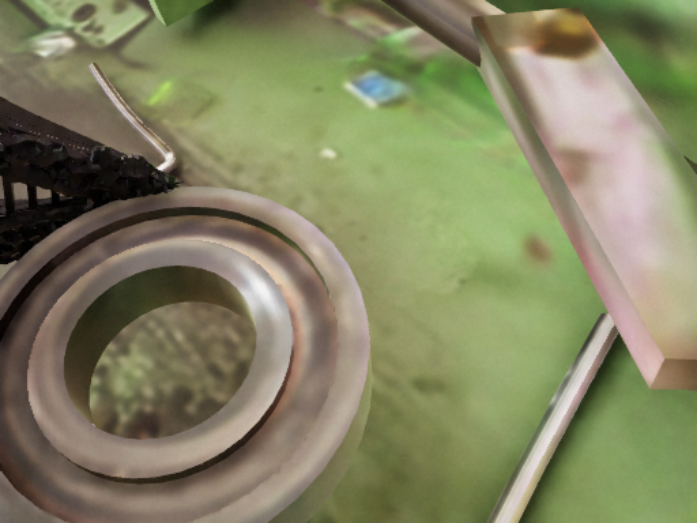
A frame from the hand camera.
1. What depth would a depth sensor at the camera report for the thin bent metal rod at (155, 143)? Reply in plain English.
Judging by eye, the thin bent metal rod at (155, 143) is 27.2cm from the camera.
2. Between point (606, 313) and the thin bent metal rod at (155, 143), how far is it? Reply in plain English.
distance from the thin bent metal rod at (155, 143) to point (606, 313) is roughly 17.1cm
3. Quick one: depth of point (174, 70)? Reply in plain English.
Point (174, 70) sits 30.1cm from the camera.
4. How far into the scene is point (18, 398), counting from the camera? Reply in plain English.
The camera is separated from point (18, 398) by 13.7cm.
5. How far back from the lens is point (606, 313)? Reply in plain English.
Judging by eye, point (606, 313) is 20.3cm from the camera.
6. Camera distance of point (635, 27)? Reply in plain English.
From where the picture was taken, point (635, 27) is about 19.2cm away.
7. How far off is point (128, 90) from whoever took this picture? Reply in plain English.
From the lens, point (128, 90) is about 29.9cm away.
8. What's the depth to point (226, 29)? Reply in plain English.
The depth at point (226, 29) is 31.0cm.
